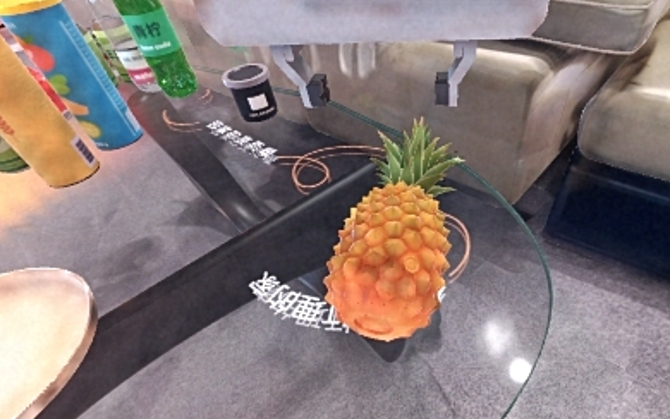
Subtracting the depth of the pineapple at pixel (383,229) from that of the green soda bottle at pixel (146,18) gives 15.6 inches.
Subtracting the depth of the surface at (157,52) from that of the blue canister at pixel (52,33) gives -5.9 inches.
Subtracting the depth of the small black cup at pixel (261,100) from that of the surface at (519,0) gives -17.9 inches.
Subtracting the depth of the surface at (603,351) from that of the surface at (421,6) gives -15.4 inches.
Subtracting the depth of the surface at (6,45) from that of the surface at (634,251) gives 5.3 inches.
